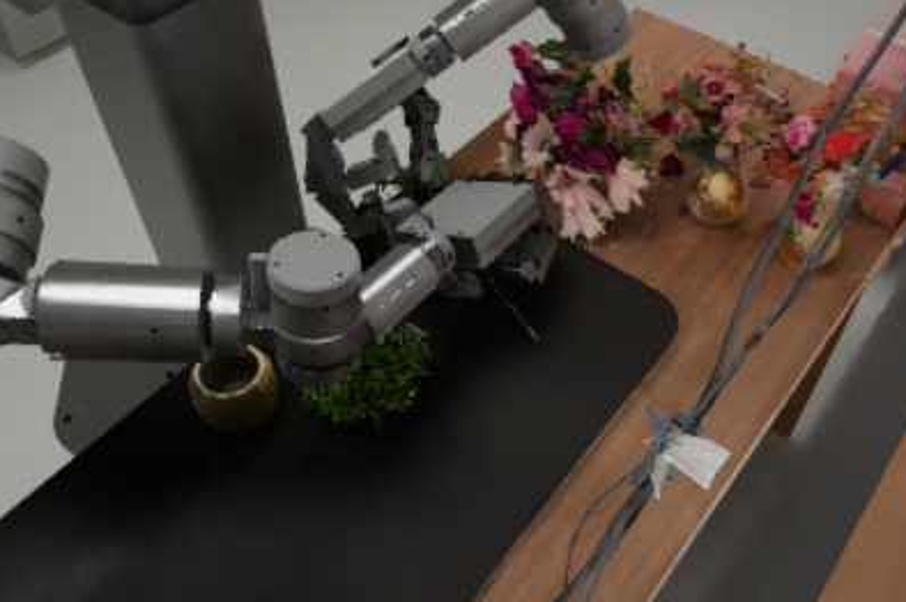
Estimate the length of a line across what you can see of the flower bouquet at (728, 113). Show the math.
Physical size: about 10.8 cm
Endpoints: (674, 146), (763, 93)
Size in the image = sqrt((763 - 674)^2 + (146 - 93)^2) = 104 px
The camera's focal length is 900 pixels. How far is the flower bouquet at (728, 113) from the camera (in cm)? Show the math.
Depth = focal length * physical size / size in the image = 900 * 10.8 / 104 = 93.5 cm
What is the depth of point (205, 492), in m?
0.817
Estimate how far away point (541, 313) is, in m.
0.970
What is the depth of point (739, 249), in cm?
105.2
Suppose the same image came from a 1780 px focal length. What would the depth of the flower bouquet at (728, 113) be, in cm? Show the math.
Depth = focal length * physical size / size in the image = 1780 * 10.8 / 104 = 184.8 cm
